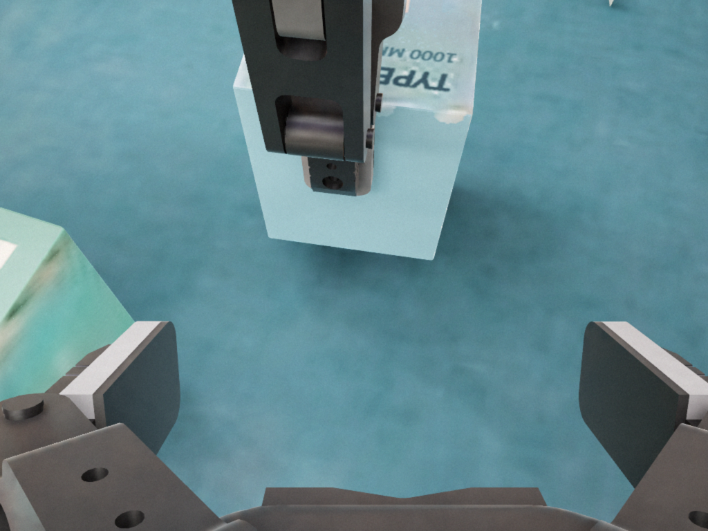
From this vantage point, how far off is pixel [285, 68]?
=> Approx. 124 mm.
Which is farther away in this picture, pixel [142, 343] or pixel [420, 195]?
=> Pixel [420, 195].
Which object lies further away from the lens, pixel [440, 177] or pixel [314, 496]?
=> Pixel [440, 177].
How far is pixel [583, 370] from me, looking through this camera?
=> Approx. 129 mm.
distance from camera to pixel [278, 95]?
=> Approx. 132 mm.
